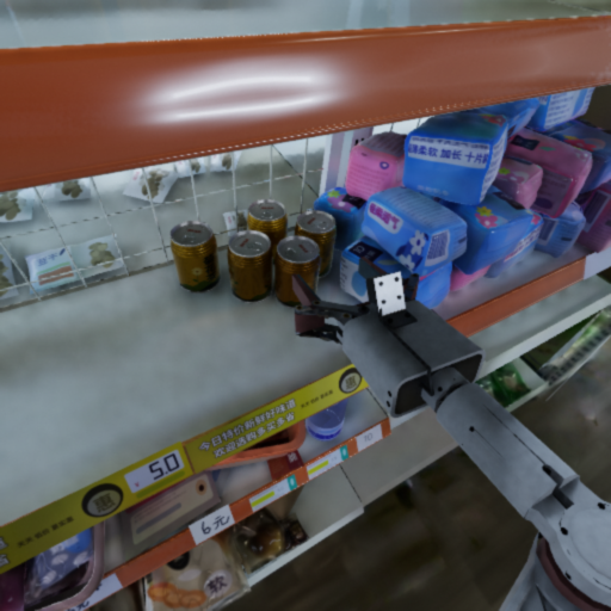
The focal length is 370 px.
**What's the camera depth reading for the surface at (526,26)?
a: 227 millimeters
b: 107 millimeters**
a

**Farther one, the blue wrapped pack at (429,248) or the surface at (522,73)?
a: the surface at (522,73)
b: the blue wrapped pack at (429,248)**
b

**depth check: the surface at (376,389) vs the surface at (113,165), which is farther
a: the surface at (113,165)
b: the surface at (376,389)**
b

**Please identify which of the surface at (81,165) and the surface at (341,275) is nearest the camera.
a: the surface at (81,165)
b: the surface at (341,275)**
a

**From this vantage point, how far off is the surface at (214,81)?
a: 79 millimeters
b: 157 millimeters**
b

